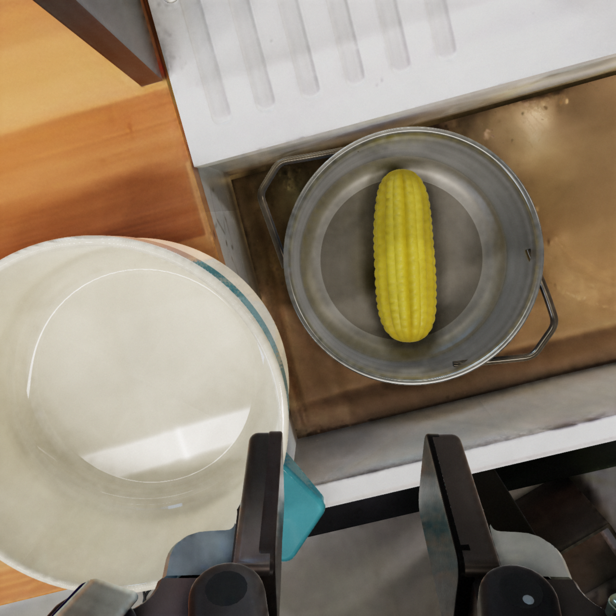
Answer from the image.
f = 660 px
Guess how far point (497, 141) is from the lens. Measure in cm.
around 35.3 cm
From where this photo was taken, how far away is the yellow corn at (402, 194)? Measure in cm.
around 33.7 cm
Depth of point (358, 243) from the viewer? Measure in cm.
around 36.7 cm
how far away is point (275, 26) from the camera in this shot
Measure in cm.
around 25.6 cm
